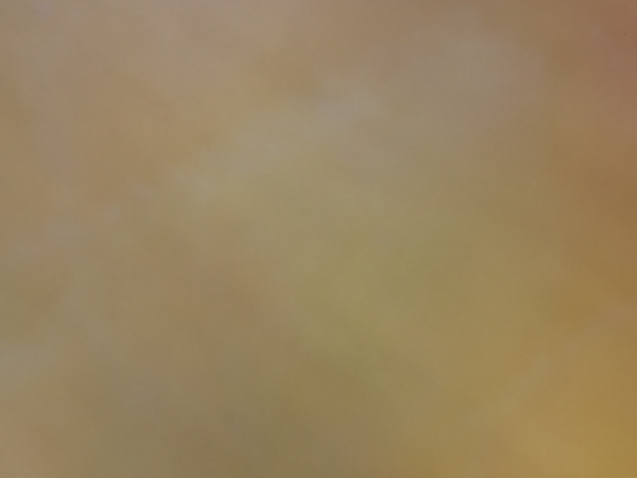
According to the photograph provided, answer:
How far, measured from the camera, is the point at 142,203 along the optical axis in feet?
0.844

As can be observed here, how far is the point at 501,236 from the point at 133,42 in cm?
7.8

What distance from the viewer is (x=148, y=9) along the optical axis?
27.3 centimetres

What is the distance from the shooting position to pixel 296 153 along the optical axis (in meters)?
0.254

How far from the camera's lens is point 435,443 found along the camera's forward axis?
230 mm

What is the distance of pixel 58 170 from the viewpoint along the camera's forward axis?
26.4 centimetres

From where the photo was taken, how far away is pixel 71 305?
0.830 feet

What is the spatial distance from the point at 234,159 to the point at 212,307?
0.027 meters

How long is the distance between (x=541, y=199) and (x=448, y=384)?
3.3 cm

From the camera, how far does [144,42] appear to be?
0.270 meters

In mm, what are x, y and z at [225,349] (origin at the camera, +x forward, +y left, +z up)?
(243, 15, -18)

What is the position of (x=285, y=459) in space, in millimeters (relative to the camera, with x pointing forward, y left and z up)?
(234, 5, -34)

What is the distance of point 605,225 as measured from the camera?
0.777 feet

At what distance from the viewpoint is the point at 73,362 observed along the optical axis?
249 millimetres

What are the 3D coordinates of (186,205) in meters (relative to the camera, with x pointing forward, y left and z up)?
(0.255, 0.023, 0.006)
